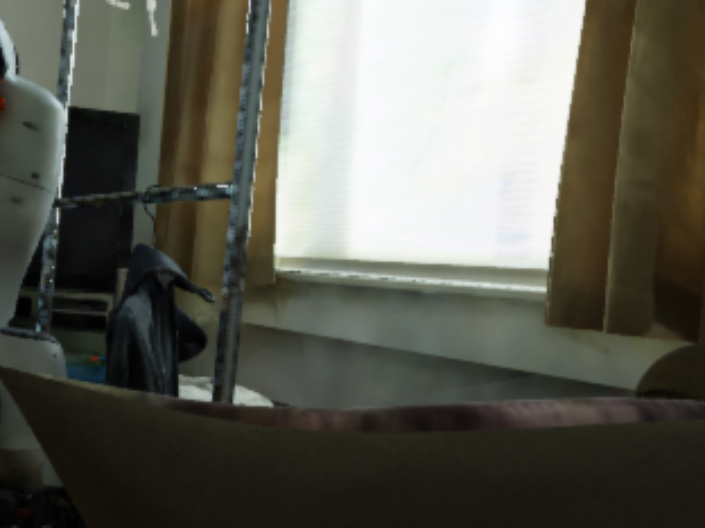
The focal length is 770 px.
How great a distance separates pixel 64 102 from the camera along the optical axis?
55.67 inches

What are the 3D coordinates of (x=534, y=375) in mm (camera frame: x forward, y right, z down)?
(1667, 379, 240)

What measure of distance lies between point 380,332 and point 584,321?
65.1 cm

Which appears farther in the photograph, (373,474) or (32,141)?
(32,141)

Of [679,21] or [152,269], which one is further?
[679,21]

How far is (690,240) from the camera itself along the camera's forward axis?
132.6 cm

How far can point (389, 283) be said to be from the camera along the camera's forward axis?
187.5 centimetres

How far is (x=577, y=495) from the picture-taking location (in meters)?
0.346

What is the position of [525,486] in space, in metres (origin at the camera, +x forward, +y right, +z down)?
(0.338, 0.074, 0.097)

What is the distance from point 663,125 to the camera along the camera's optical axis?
1.288 metres

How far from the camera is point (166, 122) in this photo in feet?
8.465

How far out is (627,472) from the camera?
0.351m

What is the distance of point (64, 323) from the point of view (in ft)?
7.841

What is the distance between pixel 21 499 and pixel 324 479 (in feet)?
2.081

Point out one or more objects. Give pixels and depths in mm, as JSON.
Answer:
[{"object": "dark garment", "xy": [143, 314], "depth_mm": 902}, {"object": "clothes rack", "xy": [242, 208], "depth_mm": 865}]

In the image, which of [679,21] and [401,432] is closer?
[401,432]

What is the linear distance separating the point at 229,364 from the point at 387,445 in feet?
1.843

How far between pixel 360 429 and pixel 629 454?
0.400ft
